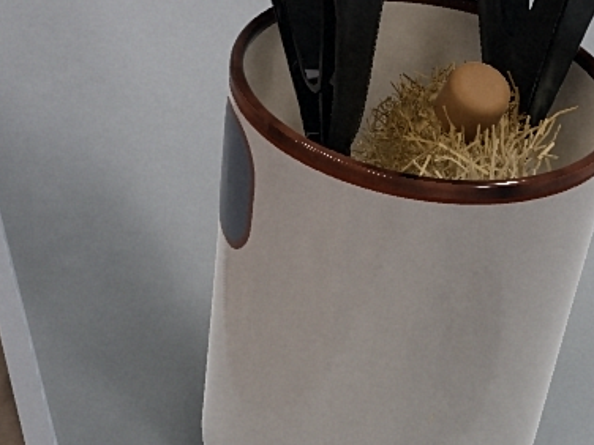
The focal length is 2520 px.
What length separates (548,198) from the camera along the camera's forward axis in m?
0.47

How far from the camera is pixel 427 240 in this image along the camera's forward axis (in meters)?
0.47

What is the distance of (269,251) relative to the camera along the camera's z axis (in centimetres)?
48.4

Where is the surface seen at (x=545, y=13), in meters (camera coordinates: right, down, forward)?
(0.049, -0.041, 0.493)

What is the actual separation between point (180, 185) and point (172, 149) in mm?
17

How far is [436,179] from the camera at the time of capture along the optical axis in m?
0.46

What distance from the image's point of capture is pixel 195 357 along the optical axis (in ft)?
1.86

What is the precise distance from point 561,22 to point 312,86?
50mm

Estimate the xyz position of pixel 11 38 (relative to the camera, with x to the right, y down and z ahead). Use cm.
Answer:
(-7.6, -4.9, 67.9)

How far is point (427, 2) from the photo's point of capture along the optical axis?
1.719 ft

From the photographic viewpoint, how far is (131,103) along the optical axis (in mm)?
658

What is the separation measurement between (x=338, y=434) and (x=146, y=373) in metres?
0.08

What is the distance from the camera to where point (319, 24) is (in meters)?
0.49

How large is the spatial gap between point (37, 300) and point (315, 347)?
0.11 metres

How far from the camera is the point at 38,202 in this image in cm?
61.2

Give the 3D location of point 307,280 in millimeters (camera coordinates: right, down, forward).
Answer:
(2, 11, 480)
